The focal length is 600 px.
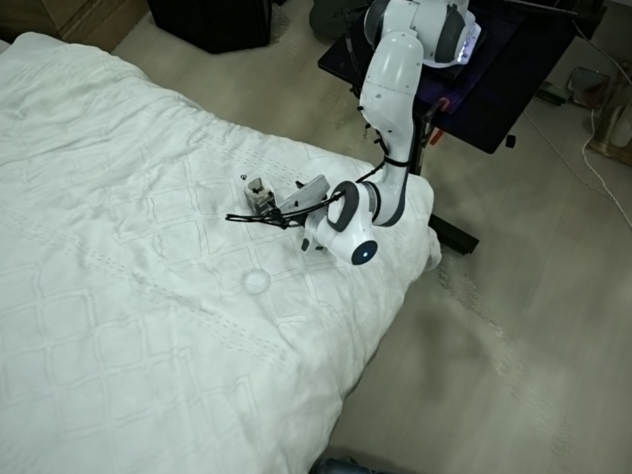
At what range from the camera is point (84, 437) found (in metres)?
1.360

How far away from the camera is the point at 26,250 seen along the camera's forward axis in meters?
1.594

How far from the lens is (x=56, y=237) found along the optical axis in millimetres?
1611

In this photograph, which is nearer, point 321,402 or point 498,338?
point 321,402

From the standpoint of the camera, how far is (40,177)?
1716mm

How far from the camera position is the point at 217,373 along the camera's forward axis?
1426 mm

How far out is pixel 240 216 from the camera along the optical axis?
119.2 centimetres

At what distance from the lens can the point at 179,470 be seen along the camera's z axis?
4.284 ft

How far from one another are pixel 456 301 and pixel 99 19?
6.661 feet

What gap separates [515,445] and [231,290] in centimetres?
113.1

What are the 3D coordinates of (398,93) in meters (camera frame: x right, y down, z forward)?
(0.165, -0.287, 1.193)

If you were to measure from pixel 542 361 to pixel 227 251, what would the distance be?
1227 millimetres

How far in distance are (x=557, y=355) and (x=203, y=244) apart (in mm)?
1330

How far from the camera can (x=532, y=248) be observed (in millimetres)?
2305

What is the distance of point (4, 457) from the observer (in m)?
1.350

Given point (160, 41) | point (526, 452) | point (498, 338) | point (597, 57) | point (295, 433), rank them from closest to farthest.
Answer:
point (295, 433) → point (526, 452) → point (498, 338) → point (597, 57) → point (160, 41)

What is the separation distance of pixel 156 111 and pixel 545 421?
63.87 inches

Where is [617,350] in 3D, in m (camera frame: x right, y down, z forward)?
(1.068, 0.401, 2.106)

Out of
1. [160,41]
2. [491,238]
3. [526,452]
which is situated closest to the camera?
[526,452]

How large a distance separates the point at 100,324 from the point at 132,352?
0.117 m

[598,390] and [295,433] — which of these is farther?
[598,390]

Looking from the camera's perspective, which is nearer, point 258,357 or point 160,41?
point 258,357

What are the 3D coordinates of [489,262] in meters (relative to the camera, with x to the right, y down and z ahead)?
(0.667, 0.098, 2.289)
